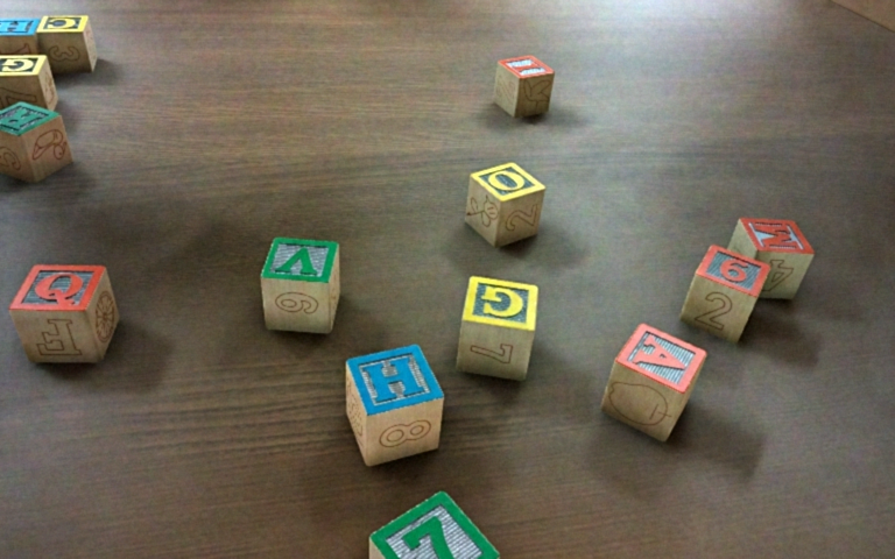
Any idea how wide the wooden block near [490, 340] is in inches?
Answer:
1.2 in
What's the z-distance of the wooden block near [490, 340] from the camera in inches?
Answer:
12.1 in
